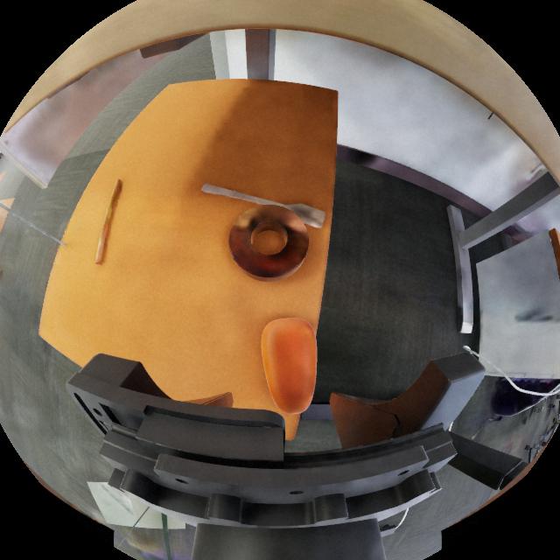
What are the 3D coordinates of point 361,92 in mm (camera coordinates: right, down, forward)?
(312, -716, 565)

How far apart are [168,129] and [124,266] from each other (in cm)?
23.9

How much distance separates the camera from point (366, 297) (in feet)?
2.57

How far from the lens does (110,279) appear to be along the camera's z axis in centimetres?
20.2

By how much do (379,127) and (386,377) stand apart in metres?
1.03

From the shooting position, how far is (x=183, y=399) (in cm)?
17.7

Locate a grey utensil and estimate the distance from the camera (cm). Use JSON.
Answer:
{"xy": [312, 220], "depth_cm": 22.6}

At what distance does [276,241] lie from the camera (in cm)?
22.1

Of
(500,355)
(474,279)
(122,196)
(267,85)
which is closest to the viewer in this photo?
(122,196)

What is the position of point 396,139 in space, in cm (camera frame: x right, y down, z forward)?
(52.6, -63.2, 73.3)

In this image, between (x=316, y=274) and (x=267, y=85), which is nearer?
(x=316, y=274)

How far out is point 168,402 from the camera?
36 mm

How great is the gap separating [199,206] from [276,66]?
767 mm

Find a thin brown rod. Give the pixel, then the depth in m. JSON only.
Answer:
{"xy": [101, 245], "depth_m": 0.205}

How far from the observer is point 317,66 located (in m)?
0.50

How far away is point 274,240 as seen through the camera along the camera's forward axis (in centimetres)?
22.1

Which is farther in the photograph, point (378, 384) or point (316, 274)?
point (378, 384)

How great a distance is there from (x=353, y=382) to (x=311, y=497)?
0.80 metres

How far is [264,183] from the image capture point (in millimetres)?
239
